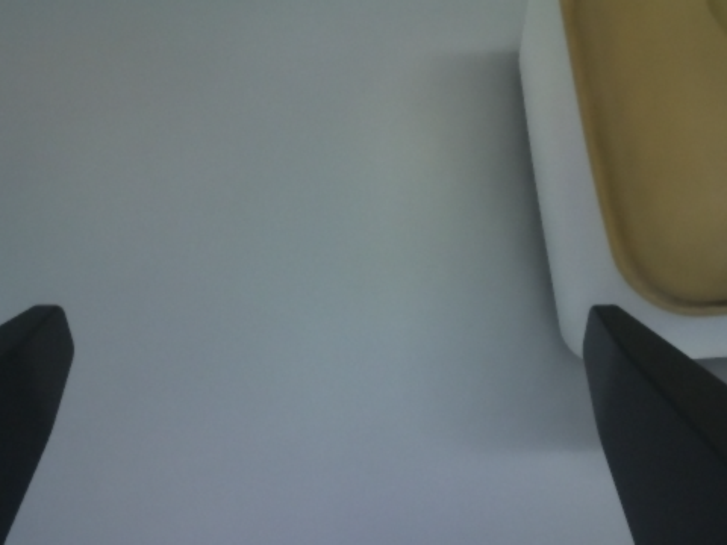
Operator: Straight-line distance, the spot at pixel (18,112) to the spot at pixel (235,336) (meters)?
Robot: About 0.206 meters, straight-line.
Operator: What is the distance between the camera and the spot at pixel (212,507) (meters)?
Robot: About 0.384 meters from the camera.
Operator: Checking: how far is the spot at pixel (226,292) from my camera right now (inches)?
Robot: Estimated at 16.8 inches.
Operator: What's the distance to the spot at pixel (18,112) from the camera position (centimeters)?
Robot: Estimated at 47.0 centimeters.
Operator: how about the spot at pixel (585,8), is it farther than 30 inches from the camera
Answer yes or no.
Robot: No.
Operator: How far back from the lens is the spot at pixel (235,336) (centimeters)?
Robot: I'd estimate 41.7 centimeters.
